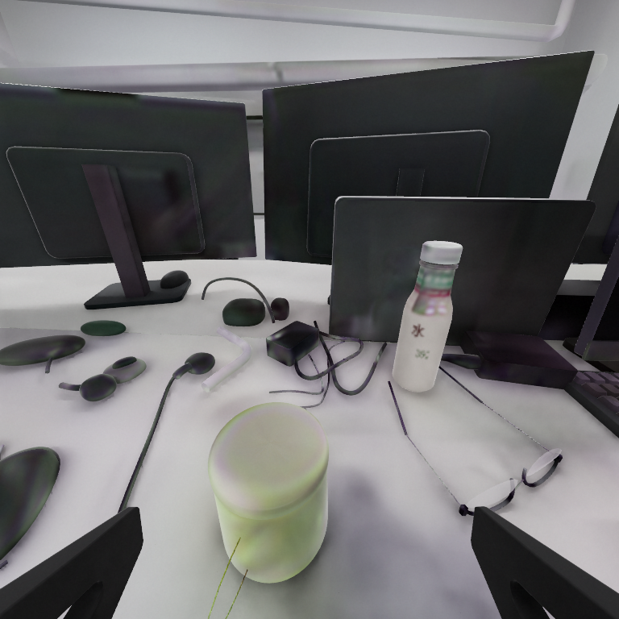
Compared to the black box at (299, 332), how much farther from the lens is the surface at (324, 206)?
142 millimetres.
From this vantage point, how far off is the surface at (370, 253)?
393 millimetres.
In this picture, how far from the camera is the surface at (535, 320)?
417 millimetres.
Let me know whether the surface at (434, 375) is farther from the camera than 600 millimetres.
No.
